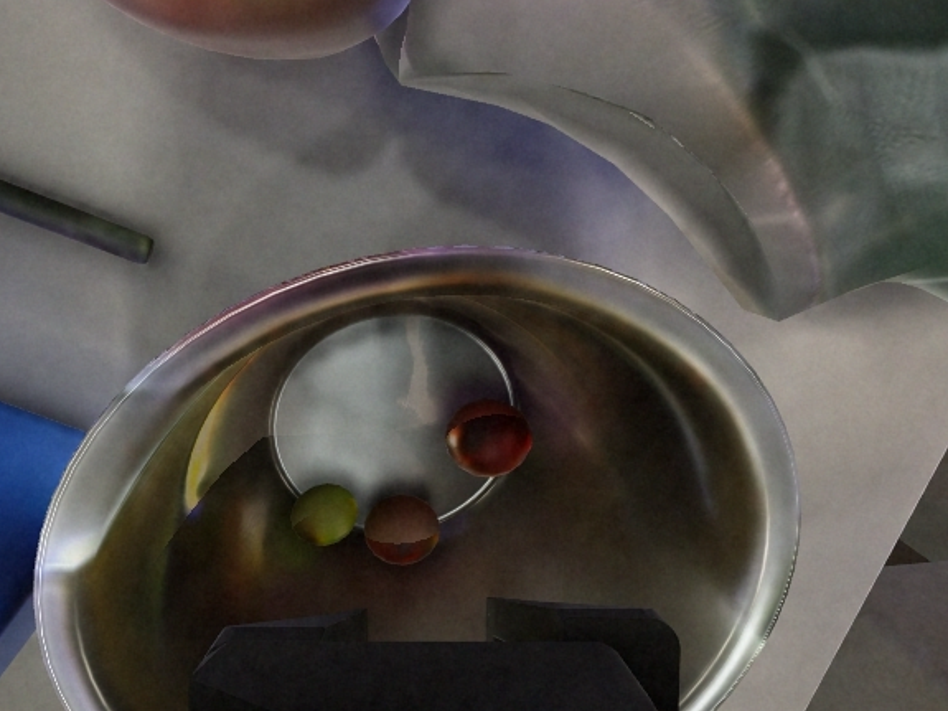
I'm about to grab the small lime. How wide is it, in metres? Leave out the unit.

0.025

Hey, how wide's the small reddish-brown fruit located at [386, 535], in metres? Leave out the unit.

0.029

